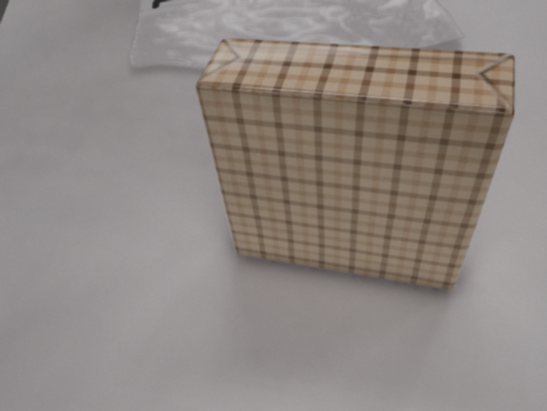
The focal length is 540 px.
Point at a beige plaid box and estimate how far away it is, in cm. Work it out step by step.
Position in the image: (418, 185)
Edges: (212, 156), (494, 172)
Size in the image = sqrt((494 - 212)**2 + (172 - 156)**2) = 282 px
Real size ~ 10.0 cm
Distance = focal length * real size / size in the image = 540 * 10.0 / 282 = 19.1 cm
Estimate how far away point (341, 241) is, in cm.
22.5
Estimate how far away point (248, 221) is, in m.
0.231
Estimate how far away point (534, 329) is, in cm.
22.2
